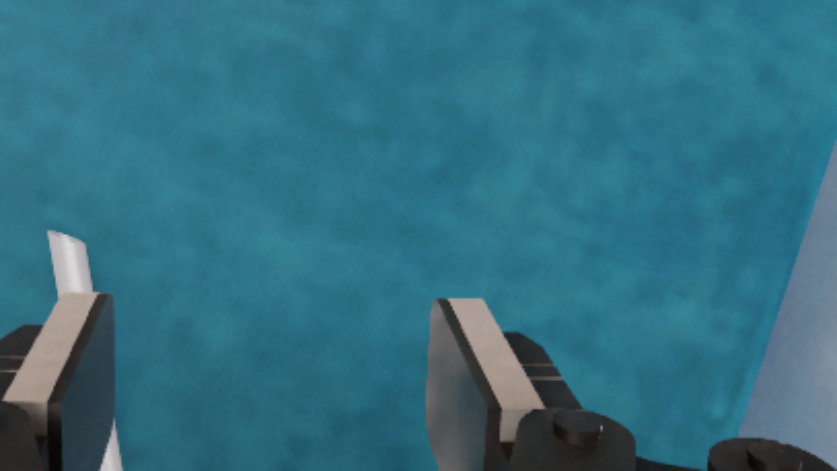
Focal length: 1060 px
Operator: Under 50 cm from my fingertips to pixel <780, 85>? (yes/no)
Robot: yes
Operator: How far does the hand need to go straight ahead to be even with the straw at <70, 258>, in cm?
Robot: 16.5 cm
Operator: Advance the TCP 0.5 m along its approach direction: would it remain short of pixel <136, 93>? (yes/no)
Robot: no
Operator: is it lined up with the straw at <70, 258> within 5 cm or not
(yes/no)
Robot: no
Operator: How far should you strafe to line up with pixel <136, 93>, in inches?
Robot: left by 1.6 in
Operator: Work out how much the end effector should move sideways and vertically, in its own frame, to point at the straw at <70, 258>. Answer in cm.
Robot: left by 6.0 cm; down by 4.0 cm
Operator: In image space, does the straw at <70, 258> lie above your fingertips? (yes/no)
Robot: yes
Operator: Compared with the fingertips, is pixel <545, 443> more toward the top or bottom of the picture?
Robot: bottom
